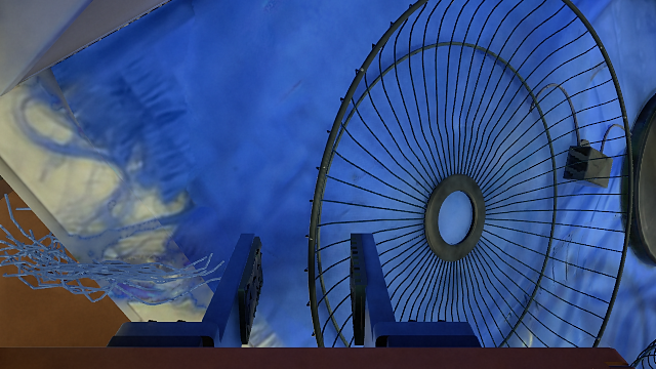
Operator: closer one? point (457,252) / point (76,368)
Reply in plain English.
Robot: Looks like point (76,368).
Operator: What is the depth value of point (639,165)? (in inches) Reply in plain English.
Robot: Estimated at 17.3 in.
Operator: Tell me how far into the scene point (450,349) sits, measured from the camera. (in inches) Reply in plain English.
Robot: Depth: 4.7 in.
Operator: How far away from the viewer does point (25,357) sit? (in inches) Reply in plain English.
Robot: About 4.6 in.
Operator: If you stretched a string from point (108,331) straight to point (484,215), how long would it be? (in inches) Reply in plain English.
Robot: Around 21.2 in, point to point.
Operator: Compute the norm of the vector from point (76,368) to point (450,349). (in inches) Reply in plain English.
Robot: It's about 3.4 in.
